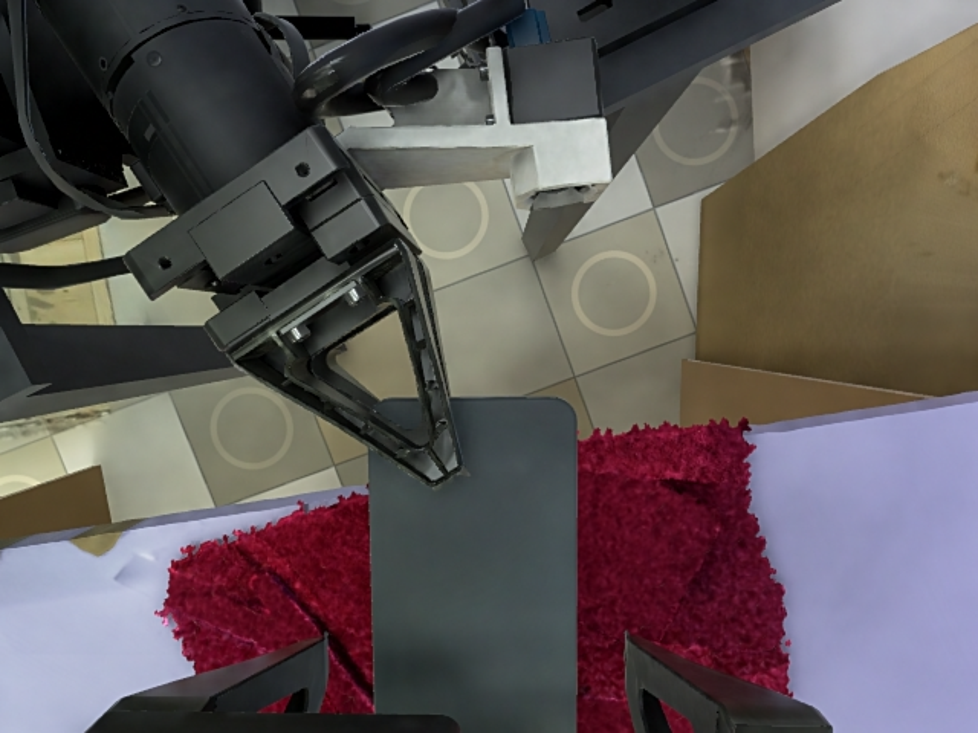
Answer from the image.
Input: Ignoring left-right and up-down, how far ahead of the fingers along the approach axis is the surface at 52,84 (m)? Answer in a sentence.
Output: Projected onto the approach axis, the distance from the fingertips to the surface at 52,84 comes to 0.021 m.
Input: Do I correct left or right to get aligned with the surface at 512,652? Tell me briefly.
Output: The surface at 512,652 is positioned to the gripper's right.
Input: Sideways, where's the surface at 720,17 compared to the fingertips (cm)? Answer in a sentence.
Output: The lateral move that lines the hand up with the surface at 720,17 is 10.1 cm right.
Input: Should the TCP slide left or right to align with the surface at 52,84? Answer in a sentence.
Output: To center on the surface at 52,84, the arm must translate left.
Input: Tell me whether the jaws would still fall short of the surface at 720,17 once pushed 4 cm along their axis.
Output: Yep.
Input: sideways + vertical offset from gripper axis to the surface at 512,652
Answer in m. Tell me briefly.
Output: Move 0.013 m right and 0.010 m down.
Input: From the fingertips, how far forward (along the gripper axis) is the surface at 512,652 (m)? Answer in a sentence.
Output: Only counting the approach direction, the surface at 512,652 is forward of the fingertip plane by 0.018 m.
